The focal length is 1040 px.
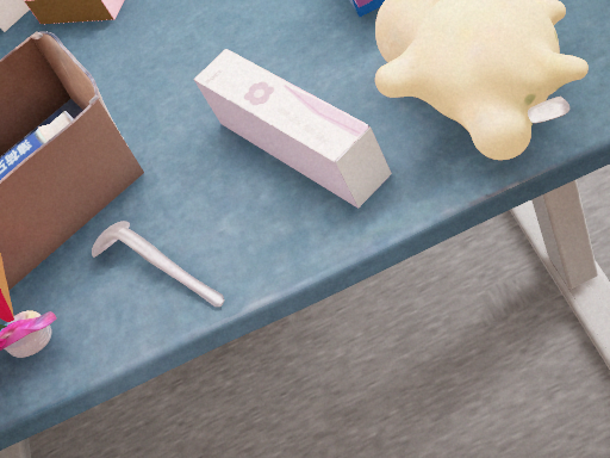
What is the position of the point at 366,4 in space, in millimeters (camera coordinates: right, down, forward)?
(61, -222, 1026)

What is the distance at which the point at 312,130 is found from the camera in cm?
87.4

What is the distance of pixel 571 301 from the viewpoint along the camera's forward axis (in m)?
1.594

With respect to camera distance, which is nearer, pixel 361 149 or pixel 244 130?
pixel 361 149

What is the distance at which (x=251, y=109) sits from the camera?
3.003ft

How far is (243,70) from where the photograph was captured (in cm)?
94.9

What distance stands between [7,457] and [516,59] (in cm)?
131.1

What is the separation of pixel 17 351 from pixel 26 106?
0.861 ft

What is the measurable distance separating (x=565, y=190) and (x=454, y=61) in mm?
656

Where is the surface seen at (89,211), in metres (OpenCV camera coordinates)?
(-0.206, -0.017, 0.992)

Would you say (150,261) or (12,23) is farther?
(12,23)

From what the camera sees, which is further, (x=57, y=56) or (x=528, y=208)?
(x=528, y=208)

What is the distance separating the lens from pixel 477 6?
819mm

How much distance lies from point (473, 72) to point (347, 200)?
0.165 metres

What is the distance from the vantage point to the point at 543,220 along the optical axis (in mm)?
1517

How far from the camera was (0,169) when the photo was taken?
0.987 m

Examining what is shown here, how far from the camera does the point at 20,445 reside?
179.8 cm
